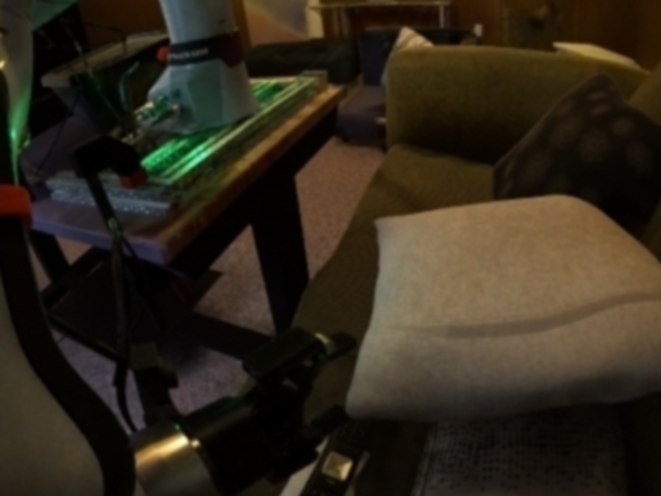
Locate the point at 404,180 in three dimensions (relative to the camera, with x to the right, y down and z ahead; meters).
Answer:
(0.204, -0.181, 1.137)

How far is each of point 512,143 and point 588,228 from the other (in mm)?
815

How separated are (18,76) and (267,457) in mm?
307

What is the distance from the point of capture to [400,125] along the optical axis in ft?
4.265

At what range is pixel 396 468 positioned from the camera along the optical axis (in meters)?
0.536

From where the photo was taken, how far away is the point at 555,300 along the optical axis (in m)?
0.382

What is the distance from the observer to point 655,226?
62.9 centimetres

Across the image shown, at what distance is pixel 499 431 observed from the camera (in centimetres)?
39.9

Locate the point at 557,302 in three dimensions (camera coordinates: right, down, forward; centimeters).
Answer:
(22.6, 5.2, 38.0)

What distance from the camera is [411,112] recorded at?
1259 mm

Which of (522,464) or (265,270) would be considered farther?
(265,270)

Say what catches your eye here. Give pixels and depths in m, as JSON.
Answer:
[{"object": "black remote control", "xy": [337, 455], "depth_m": 0.522}, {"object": "white cushion", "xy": [522, 264], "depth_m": 0.434}, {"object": "dark flower patterned pillow", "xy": [625, 159], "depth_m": 0.668}]

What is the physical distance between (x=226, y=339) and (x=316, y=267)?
51.0 centimetres

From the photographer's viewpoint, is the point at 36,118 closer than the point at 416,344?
No

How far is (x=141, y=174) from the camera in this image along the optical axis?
50.3 cm

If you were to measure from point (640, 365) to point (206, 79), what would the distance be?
668 millimetres

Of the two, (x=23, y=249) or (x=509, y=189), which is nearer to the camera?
(x=23, y=249)

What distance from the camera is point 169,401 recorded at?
0.305 metres
